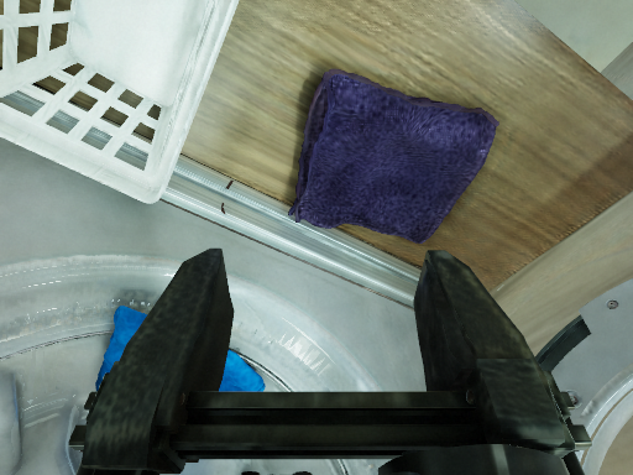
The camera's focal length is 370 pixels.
How far across, left or right, is the purple cloth at 375,176 from the jaws? Use millimeters. Answer in JSON. Count left as positive.
Answer:
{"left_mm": -37}
does the gripper's pointing line pass within 50 millimeters of the white plastic basket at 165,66
Answer in JSON.
Answer:
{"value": false}
Say whether the spot at 531,37 is less than 400 millimeters from the pincer tips. Answer in JSON.
Answer:
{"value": true}
Compare the spot at 350,139 and the spot at 27,344: which is nearer the fingertips? Answer in JSON.
Answer:
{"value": "spot at 350,139"}
From the tips of the fingers, how far forward along the approach axis is the purple cloth at 375,176? Use millimeters. Answer in JSON.
Answer:
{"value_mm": 130}
What advance is still needed to bring the fingertips level with the white plastic basket? Use millimeters. Answer in JSON.
Answer:
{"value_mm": 148}
